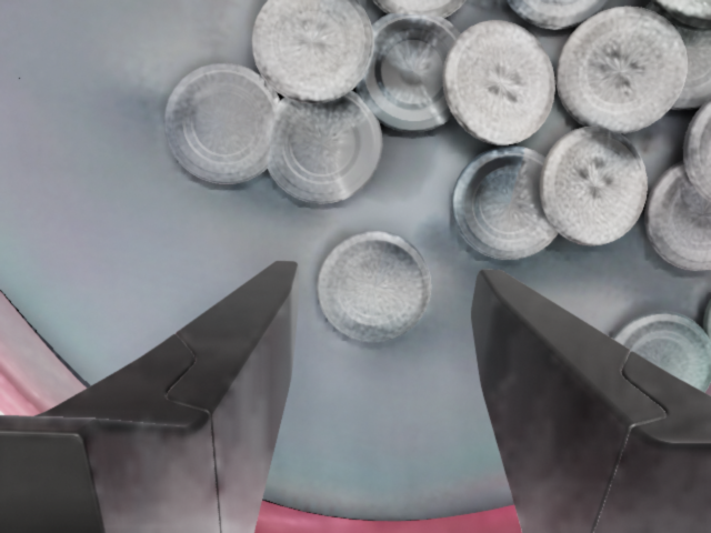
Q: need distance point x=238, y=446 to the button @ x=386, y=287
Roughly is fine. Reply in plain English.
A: The distance of point x=238, y=446 from the button @ x=386, y=287 is about 7 cm.
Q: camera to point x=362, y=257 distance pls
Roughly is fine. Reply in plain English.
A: Point x=362, y=257 is at a depth of 13 cm.
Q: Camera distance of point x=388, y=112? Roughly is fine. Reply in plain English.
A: Point x=388, y=112 sits 13 cm from the camera.
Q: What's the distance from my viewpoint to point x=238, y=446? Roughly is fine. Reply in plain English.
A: The photo places point x=238, y=446 at a depth of 7 cm.
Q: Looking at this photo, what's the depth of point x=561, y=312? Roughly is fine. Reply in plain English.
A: The z-distance from the camera to point x=561, y=312 is 9 cm.
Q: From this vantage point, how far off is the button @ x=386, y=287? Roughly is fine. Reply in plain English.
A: The button @ x=386, y=287 sits 13 cm from the camera.
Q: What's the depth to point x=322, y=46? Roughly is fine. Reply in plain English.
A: Point x=322, y=46 sits 12 cm from the camera.
